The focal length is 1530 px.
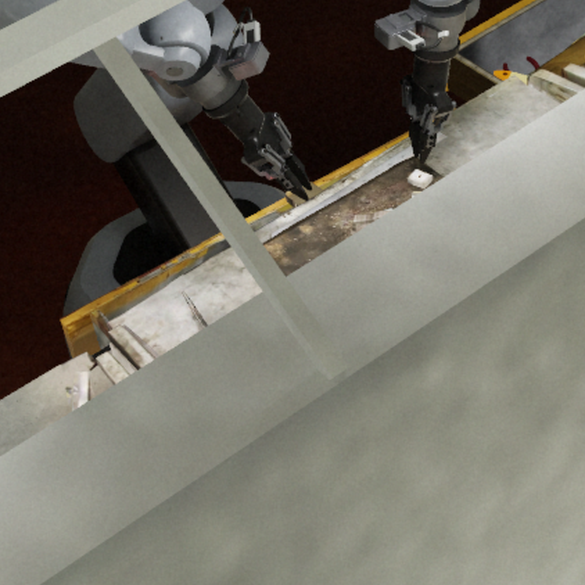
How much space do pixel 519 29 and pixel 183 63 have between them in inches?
40.51

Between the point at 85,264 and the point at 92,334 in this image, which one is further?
the point at 85,264

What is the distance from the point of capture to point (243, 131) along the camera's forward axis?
2047 mm

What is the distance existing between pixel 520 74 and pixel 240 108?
87.2 cm

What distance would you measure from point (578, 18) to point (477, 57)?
249 millimetres

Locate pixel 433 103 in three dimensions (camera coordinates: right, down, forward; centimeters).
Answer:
(19.3, -25.9, 209.8)

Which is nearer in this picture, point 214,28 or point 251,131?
point 251,131

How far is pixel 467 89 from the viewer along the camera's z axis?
2.73m

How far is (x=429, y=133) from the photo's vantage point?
213.3cm

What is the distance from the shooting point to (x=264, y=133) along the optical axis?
2.07 m

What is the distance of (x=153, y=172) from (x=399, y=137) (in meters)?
0.45

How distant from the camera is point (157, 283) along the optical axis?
2.40m

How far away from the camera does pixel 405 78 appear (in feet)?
7.04

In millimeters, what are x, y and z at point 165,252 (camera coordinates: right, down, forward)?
(-237, -74, 2866)

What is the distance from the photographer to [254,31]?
6.542 ft

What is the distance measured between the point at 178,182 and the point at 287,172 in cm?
66.2

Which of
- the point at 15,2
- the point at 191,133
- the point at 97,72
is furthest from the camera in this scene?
the point at 191,133

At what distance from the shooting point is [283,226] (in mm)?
2224

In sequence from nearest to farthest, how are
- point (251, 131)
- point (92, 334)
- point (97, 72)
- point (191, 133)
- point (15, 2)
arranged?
point (15, 2) → point (251, 131) → point (92, 334) → point (97, 72) → point (191, 133)

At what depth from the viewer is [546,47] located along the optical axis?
9.262 ft

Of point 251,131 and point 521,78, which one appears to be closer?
point 251,131

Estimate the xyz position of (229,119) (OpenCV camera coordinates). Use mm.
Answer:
(-84, -229, 2035)

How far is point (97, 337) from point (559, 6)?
1.09 m
